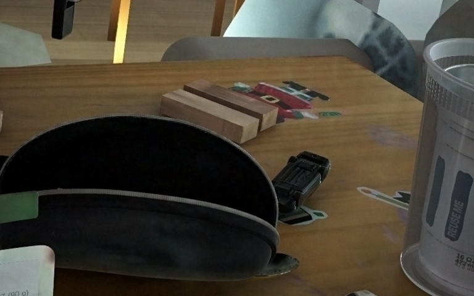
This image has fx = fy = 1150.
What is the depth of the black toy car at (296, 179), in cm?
77.6
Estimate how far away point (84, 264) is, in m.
0.621
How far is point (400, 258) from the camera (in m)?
0.738
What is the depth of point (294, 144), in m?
0.886
